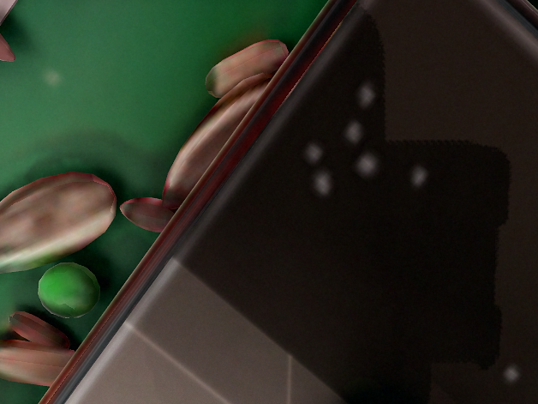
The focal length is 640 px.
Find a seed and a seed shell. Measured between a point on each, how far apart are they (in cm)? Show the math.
Seed: at (239, 63), depth ≈ 8.6 cm
Seed shell: at (28, 225), depth ≈ 8.9 cm
Difference across the image ≈ 3.7 cm
Depth difference = 8.9 − 8.6 = 0.3 cm
Total distance = √(difference across the image² + depth difference²) = √(3.7² + 0.3²) = 3.7 cm
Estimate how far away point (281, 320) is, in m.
0.083
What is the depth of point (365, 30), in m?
0.074
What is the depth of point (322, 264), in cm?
8.1
